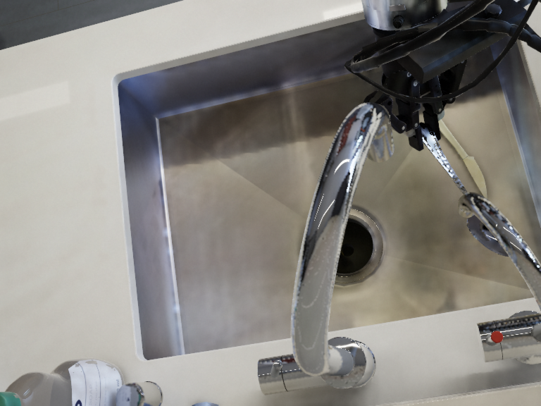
Looking from the camera, how much further away is the beige knife at 475,168 than the silver spoon at 435,151? -> 5in
Please report the distance between the lens and the surface at 22,178. -> 37in
Tell me how far into the scene the surface at 203,165 sits, measured from the camera. -> 41in
